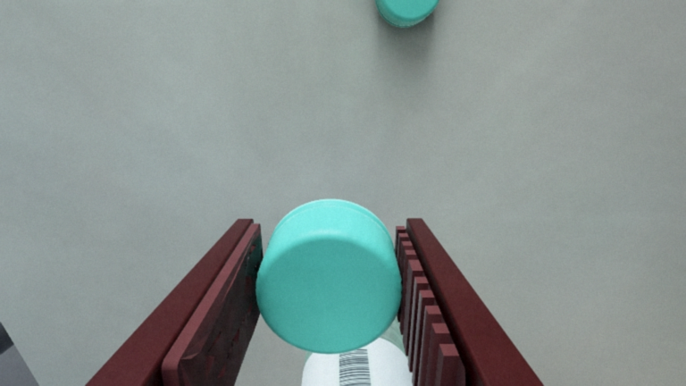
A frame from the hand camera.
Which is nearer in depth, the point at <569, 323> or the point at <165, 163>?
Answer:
I'd say the point at <165, 163>.
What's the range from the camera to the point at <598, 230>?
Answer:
Around 226 mm.
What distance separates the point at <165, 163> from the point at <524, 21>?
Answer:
I get 225 mm.
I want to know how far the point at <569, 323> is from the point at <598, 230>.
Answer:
roughly 79 mm
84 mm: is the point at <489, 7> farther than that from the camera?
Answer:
Yes
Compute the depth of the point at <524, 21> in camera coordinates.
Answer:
The depth is 183 mm.
